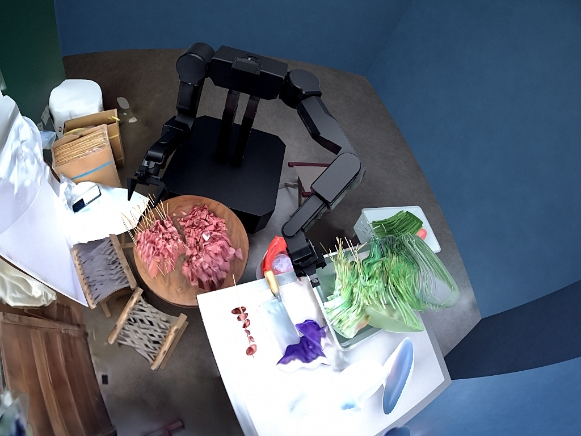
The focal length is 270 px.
Point column 282, row 261 to the green onions near column 416, row 271, how far?
Answer: Roughly 0.610 m.
Quick one: depth of the cleaver near column 281, row 330?
Answer: 0.844 m from the camera.
Along the viewing direction, how far away is the green onions near column 416, row 271?
Answer: Maybe 0.957 m.
Who is nearer to the camera, point column 226, row 269 or point column 282, row 261?
Answer: It's point column 226, row 269.
Along the viewing direction, how far away is the phone near column 88, row 196?
Answer: Somewhere near 1.058 m.
Who's farther from the camera here, point column 180, row 193 or the woven stool near column 147, row 327?
Answer: Point column 180, row 193 is the more distant one.
I need to know which of point column 335, row 403 and point column 386, row 256 is farther from the camera.
Answer: That's point column 386, row 256.
How much distance separates the camera from point column 77, row 255?
Answer: Depth: 0.936 m.
